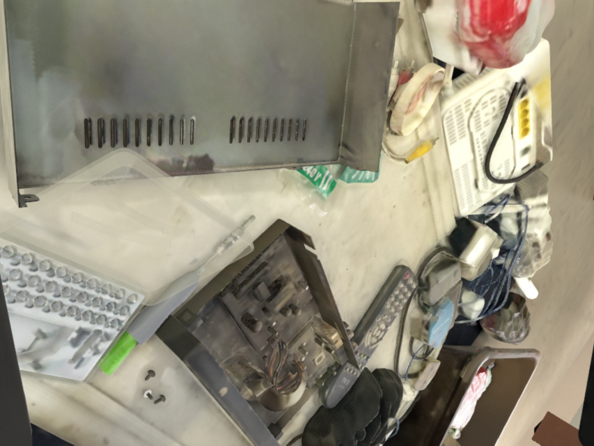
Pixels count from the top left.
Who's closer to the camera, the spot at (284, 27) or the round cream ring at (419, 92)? The spot at (284, 27)
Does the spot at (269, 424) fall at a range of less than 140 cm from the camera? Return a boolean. True
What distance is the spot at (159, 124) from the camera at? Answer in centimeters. 30.9 cm
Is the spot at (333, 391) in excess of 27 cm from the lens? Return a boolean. True
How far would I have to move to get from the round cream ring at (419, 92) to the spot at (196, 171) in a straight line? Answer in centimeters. 24.8 cm
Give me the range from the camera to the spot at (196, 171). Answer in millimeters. 334 mm
